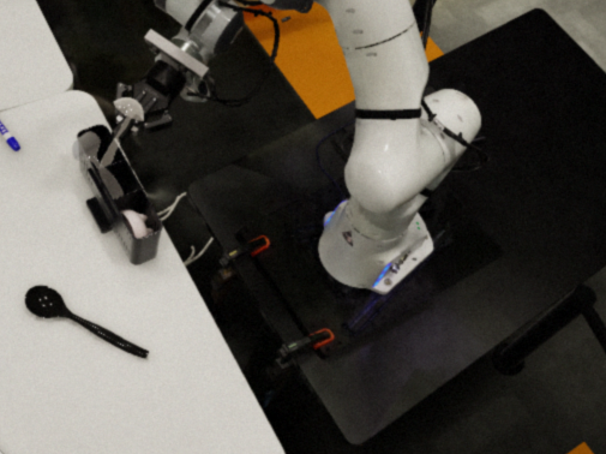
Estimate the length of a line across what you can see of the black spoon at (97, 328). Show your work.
Physical size ≈ 24.8 cm
Edge pixels: (26, 293), (148, 354)
Size in the image = √((148 - 26)² + (354 - 293)²) = 136 px
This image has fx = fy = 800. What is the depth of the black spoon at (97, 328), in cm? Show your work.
Depth = focal length · physical size / size in the image = 800 · 24.8 / 136 = 145.9 cm
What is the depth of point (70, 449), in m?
1.323
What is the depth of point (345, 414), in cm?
138.7
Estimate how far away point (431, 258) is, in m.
1.563
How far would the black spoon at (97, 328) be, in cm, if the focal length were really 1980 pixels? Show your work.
Depth = focal length · physical size / size in the image = 1980 · 24.8 / 136 = 361.1 cm
